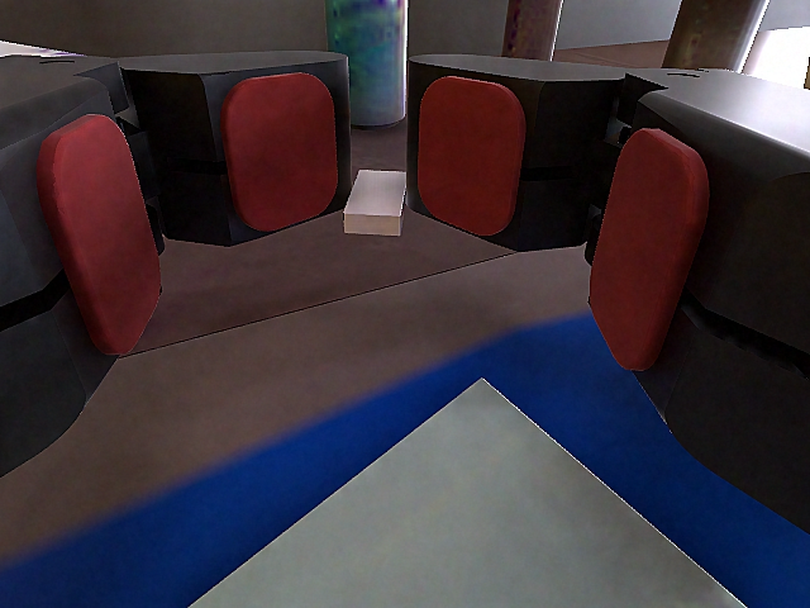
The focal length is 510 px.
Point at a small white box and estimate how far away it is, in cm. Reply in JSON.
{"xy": [377, 199], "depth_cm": 13.8}
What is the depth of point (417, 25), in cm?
42.7
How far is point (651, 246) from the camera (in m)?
0.07
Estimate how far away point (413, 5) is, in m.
0.42
